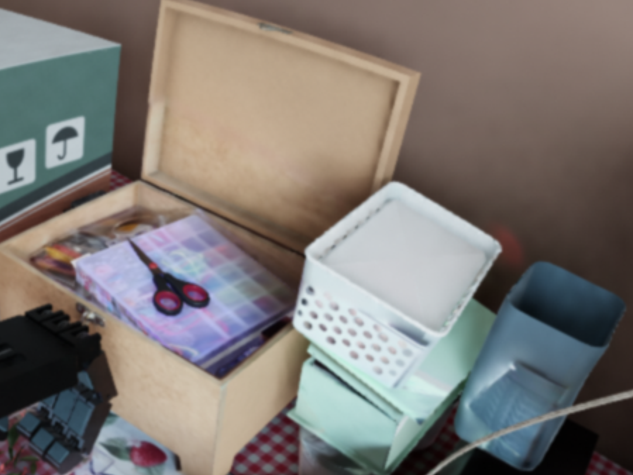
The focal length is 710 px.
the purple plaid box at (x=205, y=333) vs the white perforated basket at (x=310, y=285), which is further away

purple plaid box

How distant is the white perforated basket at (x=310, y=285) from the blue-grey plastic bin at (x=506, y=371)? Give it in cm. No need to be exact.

19

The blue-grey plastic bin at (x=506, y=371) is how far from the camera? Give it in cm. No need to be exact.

62

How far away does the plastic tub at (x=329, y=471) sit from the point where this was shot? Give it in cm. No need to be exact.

69

